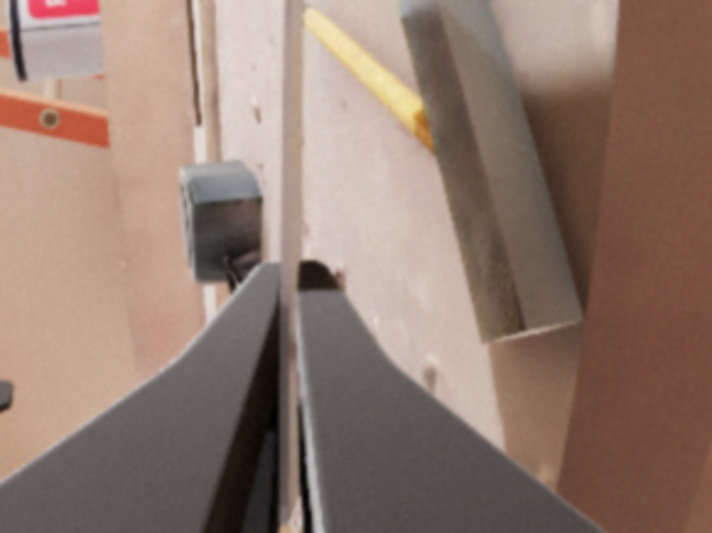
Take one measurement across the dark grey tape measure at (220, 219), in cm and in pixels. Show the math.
True span ≈ 7.3 cm
Edge pixels: (220, 162), (220, 282)
Span in the image = 282 − 162 = 120 px
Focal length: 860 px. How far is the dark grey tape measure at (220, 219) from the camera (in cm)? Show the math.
Depth = focal length × true span / span in the image = 860 × 7.3 / 120 = 52.3 cm
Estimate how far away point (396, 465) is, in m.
0.053
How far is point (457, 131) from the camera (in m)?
0.166
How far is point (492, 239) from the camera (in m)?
0.155
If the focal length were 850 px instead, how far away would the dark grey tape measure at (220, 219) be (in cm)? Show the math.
Depth = focal length × true span / span in the image = 850 × 7.3 / 120 = 51.7 cm
